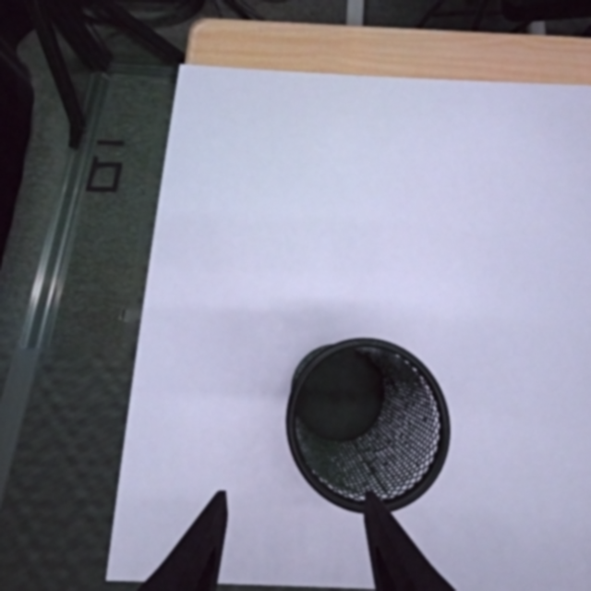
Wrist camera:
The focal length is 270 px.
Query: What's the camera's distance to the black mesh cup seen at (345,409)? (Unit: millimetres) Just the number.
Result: 236
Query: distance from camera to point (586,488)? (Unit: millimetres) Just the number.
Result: 229
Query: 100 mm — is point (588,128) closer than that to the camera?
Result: No.
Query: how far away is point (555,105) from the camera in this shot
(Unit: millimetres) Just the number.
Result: 298
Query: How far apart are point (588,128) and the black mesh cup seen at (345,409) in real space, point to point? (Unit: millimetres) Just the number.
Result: 403
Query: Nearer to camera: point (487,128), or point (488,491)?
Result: point (488,491)
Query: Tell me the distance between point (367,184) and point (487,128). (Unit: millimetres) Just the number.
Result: 152
